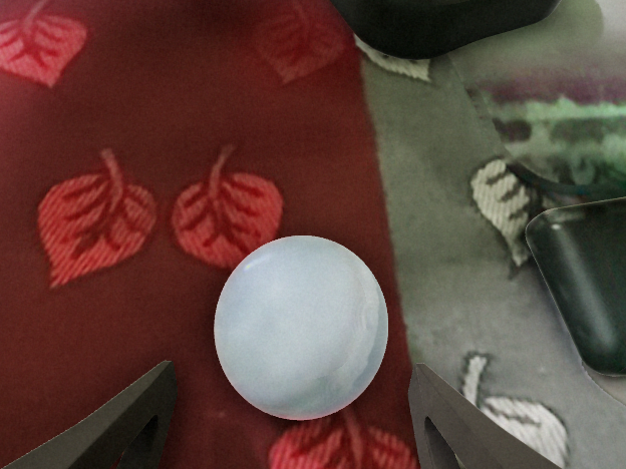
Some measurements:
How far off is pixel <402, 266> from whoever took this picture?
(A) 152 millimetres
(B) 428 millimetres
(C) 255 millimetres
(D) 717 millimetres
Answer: (A)
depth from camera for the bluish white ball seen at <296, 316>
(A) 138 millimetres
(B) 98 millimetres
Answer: (B)
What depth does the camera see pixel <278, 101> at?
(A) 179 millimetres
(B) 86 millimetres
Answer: (A)
